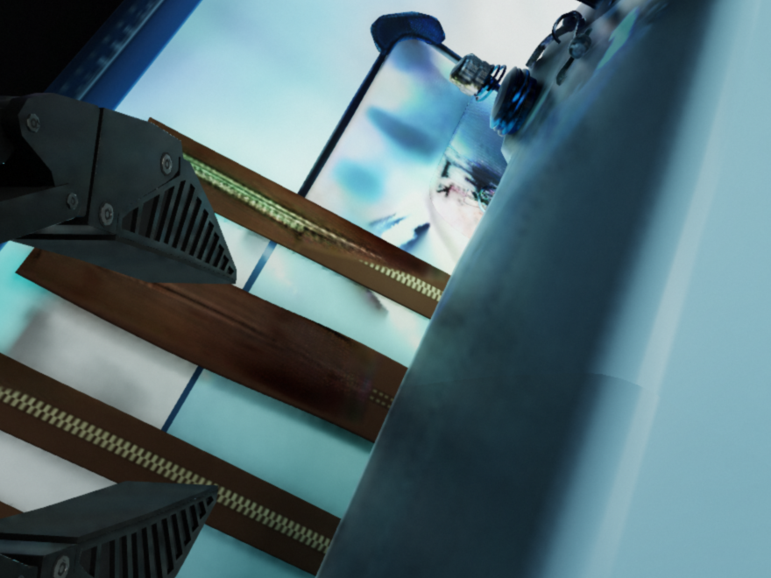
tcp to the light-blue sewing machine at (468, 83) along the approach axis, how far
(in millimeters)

9 millimeters

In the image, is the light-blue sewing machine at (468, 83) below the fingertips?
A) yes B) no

B)

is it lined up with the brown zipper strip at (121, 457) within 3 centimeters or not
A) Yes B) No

B)

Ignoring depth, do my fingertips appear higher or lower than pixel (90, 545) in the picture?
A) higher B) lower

A)

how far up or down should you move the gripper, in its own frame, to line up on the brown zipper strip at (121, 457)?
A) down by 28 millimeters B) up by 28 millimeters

A)

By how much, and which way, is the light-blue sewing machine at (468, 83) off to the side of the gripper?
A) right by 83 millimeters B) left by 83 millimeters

A)

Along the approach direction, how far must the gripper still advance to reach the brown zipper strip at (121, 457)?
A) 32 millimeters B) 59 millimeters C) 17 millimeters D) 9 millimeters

B)

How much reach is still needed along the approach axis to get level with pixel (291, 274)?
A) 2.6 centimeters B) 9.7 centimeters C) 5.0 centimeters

B)

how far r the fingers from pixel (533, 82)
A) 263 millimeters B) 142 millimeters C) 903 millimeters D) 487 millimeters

B)

